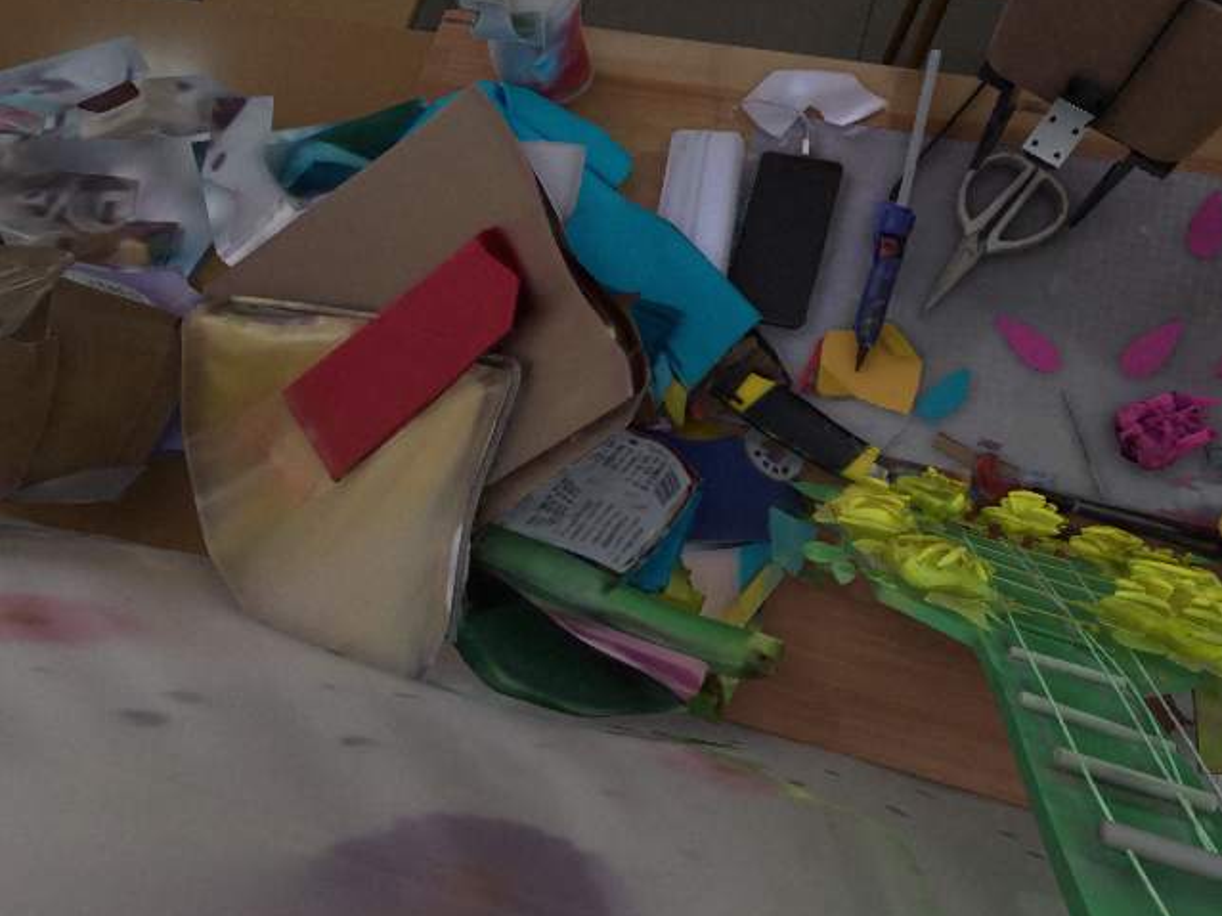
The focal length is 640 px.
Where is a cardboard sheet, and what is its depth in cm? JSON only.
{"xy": [614, 421], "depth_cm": 40.8}
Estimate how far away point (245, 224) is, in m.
0.604
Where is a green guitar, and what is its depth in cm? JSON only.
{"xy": [1163, 892], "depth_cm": 17.0}
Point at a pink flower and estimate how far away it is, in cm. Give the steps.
Pixel: (1161, 435)
Edge pixels: (1160, 395), (1179, 458)
Size in pixels = √((1179 − 1160)² + (458 − 395)²) = 66 px
Physical size ≈ 5.0 cm
Distance = focal length × physical size ÷ size in pixels = 640 × 5.0 ÷ 66 = 48.5 cm
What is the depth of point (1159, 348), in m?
0.516
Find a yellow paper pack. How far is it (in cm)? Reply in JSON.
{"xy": [412, 498], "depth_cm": 43.1}
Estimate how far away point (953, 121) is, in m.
0.574
